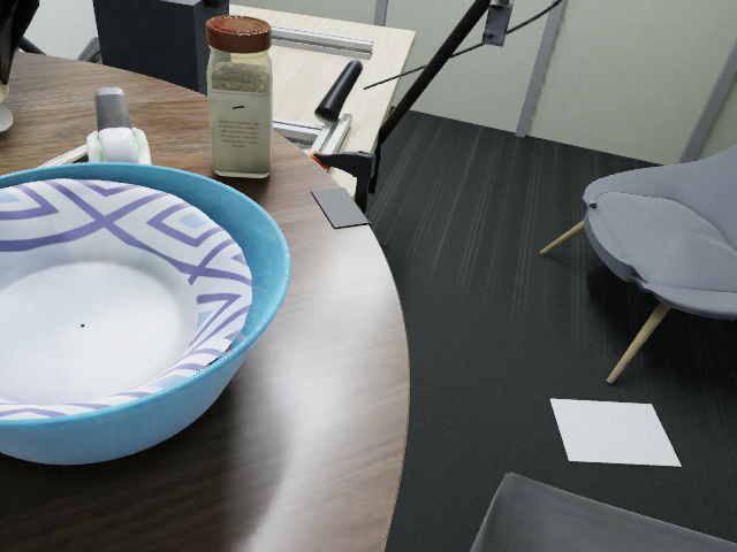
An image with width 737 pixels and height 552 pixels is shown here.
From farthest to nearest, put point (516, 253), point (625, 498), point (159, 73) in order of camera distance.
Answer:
point (516, 253), point (625, 498), point (159, 73)

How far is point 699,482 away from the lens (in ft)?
5.051

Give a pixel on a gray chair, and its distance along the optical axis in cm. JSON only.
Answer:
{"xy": [641, 214], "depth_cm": 192.5}

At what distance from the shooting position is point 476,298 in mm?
2024

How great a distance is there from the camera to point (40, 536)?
23.3 cm

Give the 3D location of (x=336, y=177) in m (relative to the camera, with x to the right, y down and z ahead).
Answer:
(-0.051, -0.158, 0.978)

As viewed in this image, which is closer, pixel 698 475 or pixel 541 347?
pixel 698 475

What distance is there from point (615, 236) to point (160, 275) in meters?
1.787

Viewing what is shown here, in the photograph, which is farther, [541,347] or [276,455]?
[541,347]

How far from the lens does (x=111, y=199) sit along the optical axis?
31.4 centimetres

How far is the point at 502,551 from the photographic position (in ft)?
3.271

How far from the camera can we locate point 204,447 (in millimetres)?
272

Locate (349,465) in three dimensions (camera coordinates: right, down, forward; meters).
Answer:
(-0.009, 0.085, 0.273)

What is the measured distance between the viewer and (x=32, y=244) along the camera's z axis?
302 millimetres

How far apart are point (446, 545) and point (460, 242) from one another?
47.30 inches

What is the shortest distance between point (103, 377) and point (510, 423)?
1483 mm

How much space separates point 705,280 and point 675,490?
1.895 feet

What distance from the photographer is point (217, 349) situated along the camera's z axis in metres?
0.251

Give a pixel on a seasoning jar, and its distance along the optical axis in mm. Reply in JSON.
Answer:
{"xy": [237, 136], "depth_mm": 436}
